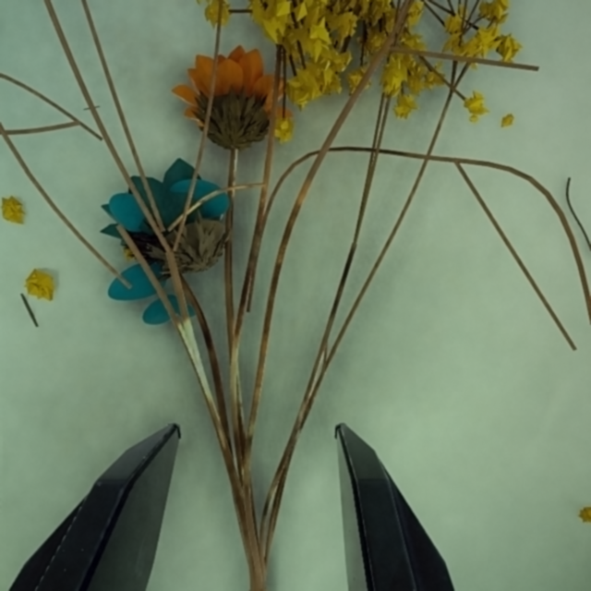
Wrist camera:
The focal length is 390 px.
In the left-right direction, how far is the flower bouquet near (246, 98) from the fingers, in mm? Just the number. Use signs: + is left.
4

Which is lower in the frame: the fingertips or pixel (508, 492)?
pixel (508, 492)

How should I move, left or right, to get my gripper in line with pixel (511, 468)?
right

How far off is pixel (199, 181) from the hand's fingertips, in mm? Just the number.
66

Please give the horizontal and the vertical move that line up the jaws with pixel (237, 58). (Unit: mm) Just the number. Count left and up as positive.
6, 90

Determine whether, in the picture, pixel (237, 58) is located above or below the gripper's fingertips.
above

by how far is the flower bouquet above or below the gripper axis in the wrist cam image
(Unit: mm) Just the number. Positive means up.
80

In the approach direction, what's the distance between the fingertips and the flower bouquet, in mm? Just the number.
33

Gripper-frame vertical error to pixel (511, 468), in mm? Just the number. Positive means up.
-39

